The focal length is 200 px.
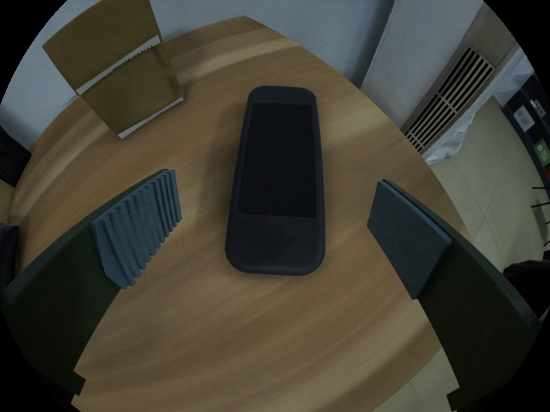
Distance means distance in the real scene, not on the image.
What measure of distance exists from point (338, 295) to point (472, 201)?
1618mm

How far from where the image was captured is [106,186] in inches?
5.97

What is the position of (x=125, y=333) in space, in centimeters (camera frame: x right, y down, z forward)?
(-12.3, 10.5, 10.9)

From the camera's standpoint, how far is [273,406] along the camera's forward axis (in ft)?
0.317

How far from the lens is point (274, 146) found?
0.136 m

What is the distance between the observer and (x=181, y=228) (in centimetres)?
14.1

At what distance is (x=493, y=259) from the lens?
2.685 feet

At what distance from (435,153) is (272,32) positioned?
4.027 ft

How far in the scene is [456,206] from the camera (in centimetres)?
94.5

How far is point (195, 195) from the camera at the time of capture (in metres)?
0.150

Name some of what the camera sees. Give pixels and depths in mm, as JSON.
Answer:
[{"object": "black handheld scanner", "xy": [265, 205], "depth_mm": 122}, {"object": "brown box", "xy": [138, 27], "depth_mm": 88}]

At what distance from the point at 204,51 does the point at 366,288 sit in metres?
0.350

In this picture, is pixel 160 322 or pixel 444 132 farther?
pixel 444 132

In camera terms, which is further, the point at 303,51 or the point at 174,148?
the point at 303,51

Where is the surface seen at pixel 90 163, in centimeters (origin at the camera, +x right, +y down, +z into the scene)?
(-21.4, -5.0, 16.1)

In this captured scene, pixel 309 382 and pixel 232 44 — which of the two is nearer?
pixel 309 382

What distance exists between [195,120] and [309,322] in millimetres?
201

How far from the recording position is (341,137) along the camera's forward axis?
0.171 meters
